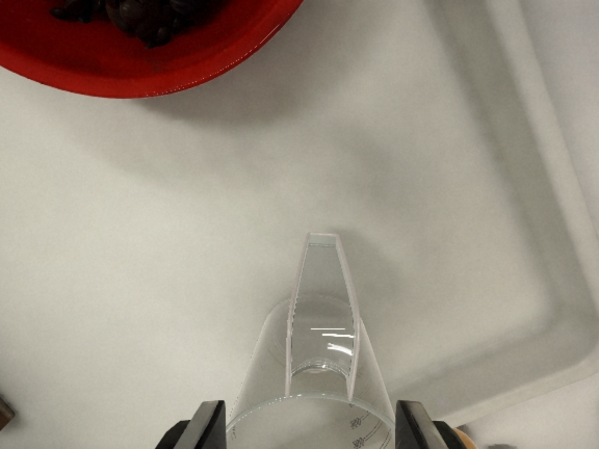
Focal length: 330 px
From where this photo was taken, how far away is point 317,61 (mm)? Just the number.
162
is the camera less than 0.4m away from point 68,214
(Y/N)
Y
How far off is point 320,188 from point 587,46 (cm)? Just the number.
14.9
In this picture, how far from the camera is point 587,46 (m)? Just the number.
0.157
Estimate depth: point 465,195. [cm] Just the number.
18.1
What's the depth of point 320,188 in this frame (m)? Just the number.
0.183
